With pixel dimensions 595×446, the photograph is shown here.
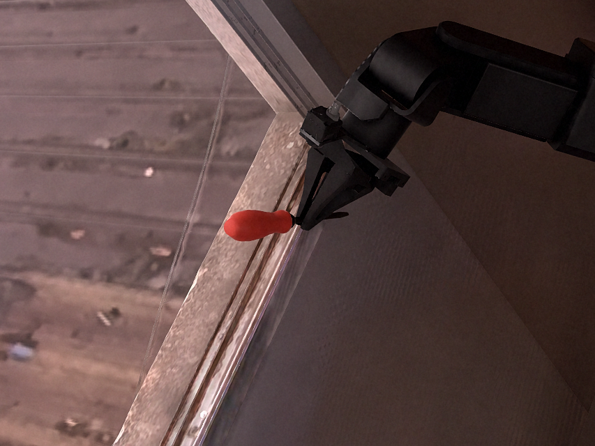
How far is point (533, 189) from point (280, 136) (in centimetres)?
44.9

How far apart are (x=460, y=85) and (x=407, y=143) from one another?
0.313 meters

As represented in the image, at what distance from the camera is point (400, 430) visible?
169.7 cm

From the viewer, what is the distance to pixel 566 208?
6.550ft

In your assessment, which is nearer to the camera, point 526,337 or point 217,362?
point 217,362

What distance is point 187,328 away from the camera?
5.047ft

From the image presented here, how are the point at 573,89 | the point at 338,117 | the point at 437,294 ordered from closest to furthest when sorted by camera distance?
the point at 338,117 → the point at 573,89 → the point at 437,294

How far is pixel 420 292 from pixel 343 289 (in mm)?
170

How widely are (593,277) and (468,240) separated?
1.325ft

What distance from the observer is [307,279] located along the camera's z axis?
1.504 m

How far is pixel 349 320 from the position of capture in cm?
157.8

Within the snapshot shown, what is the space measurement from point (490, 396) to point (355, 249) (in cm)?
41.8

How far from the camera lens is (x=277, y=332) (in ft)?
4.826

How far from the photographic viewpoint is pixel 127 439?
1.492 m

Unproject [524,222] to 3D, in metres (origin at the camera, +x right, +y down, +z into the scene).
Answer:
(0.317, 0.000, 1.899)

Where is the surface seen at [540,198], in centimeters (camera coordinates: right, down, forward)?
(34.3, -3.4, 192.7)

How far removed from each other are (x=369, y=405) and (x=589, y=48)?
0.524 m

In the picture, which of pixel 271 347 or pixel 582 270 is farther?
pixel 582 270

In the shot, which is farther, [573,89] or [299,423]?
[299,423]

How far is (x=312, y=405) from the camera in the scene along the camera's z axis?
153.9cm

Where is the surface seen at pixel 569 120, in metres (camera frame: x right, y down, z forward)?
(0.269, -0.102, 1.349)

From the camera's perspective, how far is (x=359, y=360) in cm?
160.6

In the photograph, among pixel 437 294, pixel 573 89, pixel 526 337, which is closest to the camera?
pixel 573 89
